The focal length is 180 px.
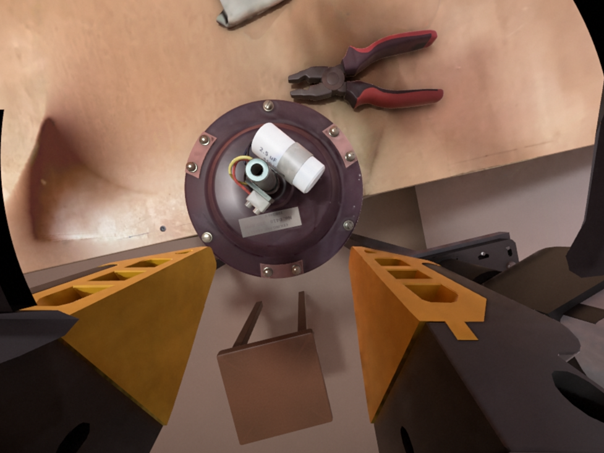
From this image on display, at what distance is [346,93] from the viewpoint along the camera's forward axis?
0.221 meters

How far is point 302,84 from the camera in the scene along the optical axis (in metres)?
0.235

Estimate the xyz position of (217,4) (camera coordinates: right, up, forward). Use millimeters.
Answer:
(-103, 272, 231)

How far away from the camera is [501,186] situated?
599 mm

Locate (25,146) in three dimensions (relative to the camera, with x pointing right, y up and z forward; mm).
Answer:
(-337, 97, 236)

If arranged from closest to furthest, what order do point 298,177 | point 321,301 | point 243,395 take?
point 298,177, point 243,395, point 321,301

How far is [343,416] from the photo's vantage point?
1.086 meters

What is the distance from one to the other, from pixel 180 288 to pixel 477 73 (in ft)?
1.296

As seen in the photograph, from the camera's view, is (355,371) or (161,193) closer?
(161,193)

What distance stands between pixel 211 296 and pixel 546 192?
1.411m

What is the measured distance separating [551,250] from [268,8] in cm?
37.5

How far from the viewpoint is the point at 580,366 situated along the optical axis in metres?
0.087

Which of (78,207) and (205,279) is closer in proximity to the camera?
(205,279)

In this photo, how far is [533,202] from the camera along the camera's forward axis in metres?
0.523

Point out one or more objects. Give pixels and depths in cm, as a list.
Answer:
- round dark maroon housing (240, 174): 16.9 cm

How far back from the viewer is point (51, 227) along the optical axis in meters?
0.240

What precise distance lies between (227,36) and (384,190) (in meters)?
0.276

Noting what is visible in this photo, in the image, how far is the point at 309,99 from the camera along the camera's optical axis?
0.749 feet
